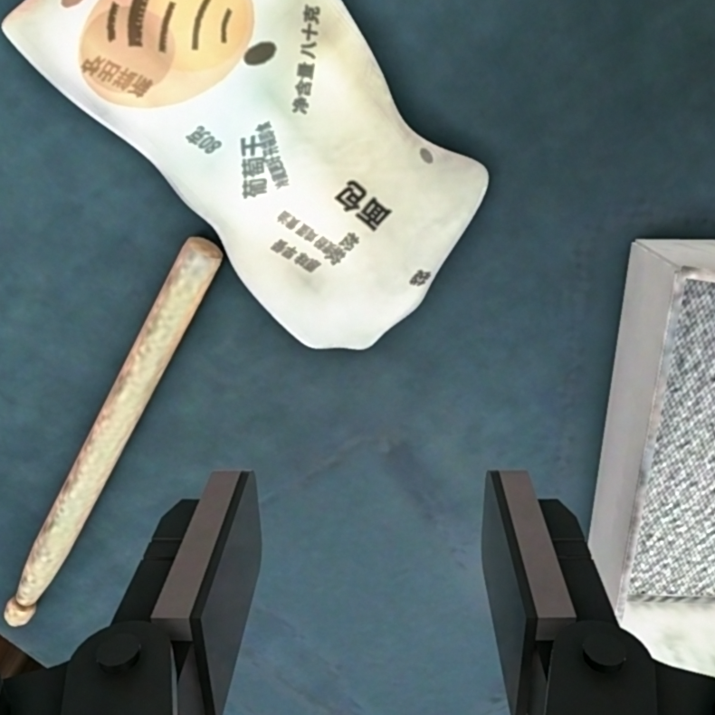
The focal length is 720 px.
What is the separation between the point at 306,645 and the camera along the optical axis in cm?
39.1

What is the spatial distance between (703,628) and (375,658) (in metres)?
0.172

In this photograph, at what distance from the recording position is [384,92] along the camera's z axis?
246 millimetres

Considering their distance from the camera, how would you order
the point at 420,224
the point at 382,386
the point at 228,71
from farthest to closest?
1. the point at 382,386
2. the point at 420,224
3. the point at 228,71

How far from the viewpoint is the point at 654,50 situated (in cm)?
25.5

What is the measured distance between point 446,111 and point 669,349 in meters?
0.121

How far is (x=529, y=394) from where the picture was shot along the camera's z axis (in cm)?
31.8

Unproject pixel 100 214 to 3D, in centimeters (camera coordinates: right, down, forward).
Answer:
(-10.2, -5.7, 29.1)

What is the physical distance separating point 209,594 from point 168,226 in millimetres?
218

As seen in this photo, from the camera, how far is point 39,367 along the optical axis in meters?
0.322

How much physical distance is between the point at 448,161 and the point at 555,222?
0.183 ft

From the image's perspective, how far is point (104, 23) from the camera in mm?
238

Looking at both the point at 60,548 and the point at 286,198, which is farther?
the point at 60,548

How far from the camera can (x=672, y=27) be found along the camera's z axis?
0.827ft

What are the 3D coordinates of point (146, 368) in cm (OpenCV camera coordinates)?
(-8.7, 0.5, 30.1)

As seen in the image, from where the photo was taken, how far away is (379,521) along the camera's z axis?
35.3cm

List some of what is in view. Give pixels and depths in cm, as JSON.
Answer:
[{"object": "white snack bag", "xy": [340, 216], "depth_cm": 25.8}, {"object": "wooden drumstick", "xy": [189, 264], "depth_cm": 28.1}]

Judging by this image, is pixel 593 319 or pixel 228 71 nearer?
pixel 228 71
